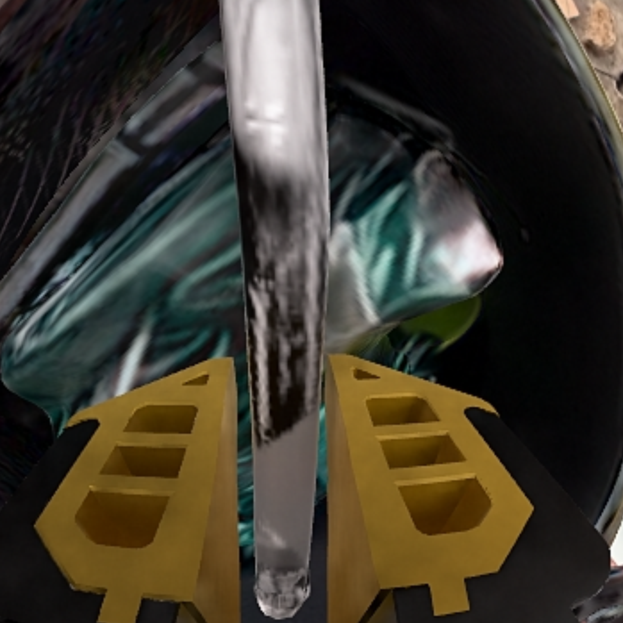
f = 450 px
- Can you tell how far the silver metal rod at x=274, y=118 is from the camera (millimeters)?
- 63 millimeters
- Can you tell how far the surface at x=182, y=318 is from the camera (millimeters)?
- 109 millimeters
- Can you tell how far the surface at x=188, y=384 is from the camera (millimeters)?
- 81 millimeters
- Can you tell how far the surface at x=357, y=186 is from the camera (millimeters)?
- 124 millimeters
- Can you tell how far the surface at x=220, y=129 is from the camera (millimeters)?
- 109 millimeters
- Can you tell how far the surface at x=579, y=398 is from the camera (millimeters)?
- 131 millimeters
